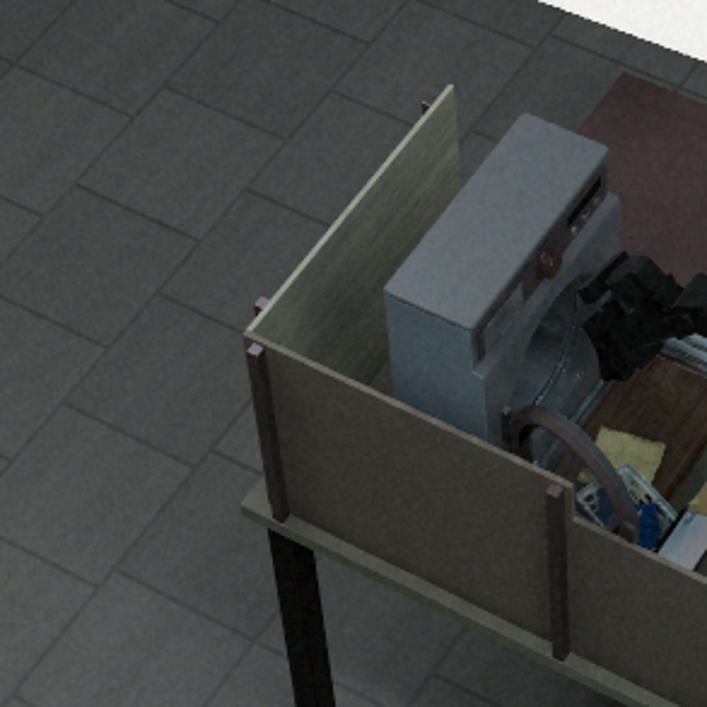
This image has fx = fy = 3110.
farther of the point at (389, 310) and the point at (117, 669)	point at (117, 669)
the point at (370, 153) / the point at (1, 577) distance (m)	1.19
distance camera to the point at (370, 153) (m)	6.18
depth to the point at (256, 582) (m)	5.56
camera-to-point at (1, 577) distance (m)	5.61
the point at (119, 375) camera depth (m)	5.88
